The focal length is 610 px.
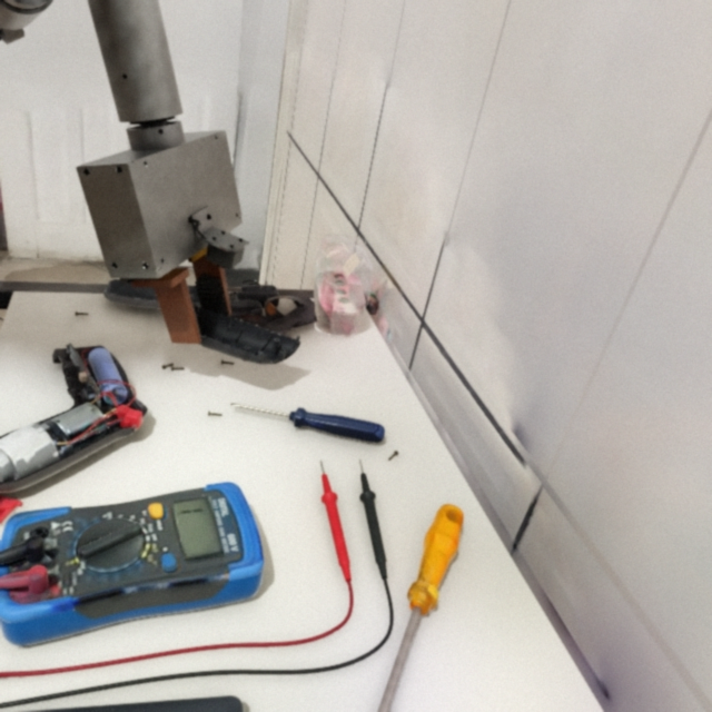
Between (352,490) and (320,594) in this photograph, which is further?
(352,490)

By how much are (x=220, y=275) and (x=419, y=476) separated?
24.9 centimetres

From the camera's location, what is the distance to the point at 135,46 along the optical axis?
42.7 cm

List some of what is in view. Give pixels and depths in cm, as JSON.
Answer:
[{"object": "black housing", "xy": [276, 350], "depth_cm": 55.3}, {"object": "blue screwdriver", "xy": [359, 429], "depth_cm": 52.2}, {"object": "opened drill", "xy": [70, 436], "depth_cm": 43.9}, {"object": "yellow screwdriver", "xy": [434, 566], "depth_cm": 40.6}, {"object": "black multimeter probe", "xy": [369, 496], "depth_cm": 46.3}]

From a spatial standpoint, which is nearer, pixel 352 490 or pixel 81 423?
pixel 81 423

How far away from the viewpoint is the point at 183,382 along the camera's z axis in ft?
1.84

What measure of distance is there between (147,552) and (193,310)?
0.21 metres

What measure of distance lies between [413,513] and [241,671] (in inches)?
6.97

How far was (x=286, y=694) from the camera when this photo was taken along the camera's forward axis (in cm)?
33.8

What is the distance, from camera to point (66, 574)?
0.34m

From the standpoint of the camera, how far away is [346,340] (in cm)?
67.4

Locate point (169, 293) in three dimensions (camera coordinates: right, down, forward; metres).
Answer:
(-0.152, -0.051, 0.500)

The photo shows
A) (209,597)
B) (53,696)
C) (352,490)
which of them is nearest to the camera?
(53,696)

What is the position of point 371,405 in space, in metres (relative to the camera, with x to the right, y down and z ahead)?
(0.014, 0.047, 0.581)

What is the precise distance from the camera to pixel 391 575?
1.373 feet

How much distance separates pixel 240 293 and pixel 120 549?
0.38m

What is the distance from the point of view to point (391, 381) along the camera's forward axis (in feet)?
2.04

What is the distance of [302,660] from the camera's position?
35.7 cm
